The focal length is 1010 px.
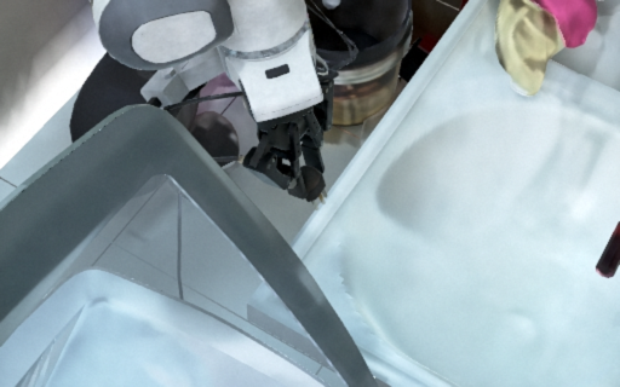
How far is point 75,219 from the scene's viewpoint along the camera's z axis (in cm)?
79.5

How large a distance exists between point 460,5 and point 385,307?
1.10 m

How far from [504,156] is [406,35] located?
85.7 centimetres

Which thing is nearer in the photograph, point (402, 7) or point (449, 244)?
point (449, 244)

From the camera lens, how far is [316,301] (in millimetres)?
954

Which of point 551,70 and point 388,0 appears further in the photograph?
point 388,0

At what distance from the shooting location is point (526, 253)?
155.3 cm

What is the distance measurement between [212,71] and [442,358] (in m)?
0.68

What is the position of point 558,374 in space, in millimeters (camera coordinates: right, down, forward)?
(352, 256, 1422)

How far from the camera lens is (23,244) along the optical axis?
767 millimetres

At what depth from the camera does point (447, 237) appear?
1558 millimetres

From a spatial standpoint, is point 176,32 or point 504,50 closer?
point 176,32

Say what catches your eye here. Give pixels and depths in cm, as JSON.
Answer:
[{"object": "power plug", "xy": [319, 184], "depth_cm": 106.7}]

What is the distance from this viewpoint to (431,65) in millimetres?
1447

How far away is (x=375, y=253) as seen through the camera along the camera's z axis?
4.668 ft

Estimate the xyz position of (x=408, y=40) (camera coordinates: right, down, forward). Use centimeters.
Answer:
(23.1, -35.9, 235.4)

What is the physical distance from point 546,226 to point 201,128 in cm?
112.6

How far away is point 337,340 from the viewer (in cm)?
97.4
